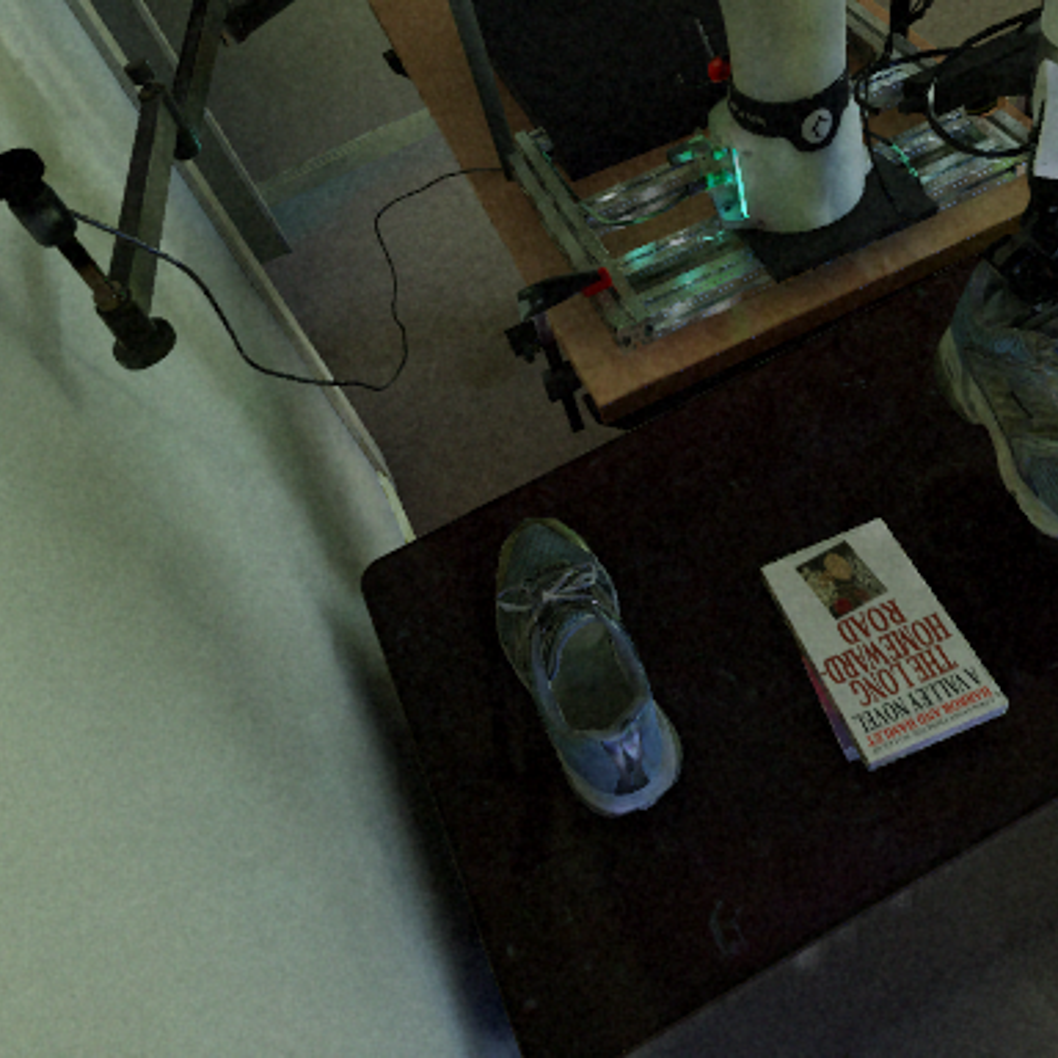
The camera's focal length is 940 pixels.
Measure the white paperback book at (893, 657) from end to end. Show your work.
True span ≈ 17.8 cm
Edge pixels: (829, 540), (940, 741)
Span in pixels = √((940 − 829)² + (741 − 540)²) = 230 px
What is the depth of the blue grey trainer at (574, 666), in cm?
71.3
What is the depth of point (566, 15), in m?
1.36
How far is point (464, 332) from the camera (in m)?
2.23
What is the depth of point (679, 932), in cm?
64.5
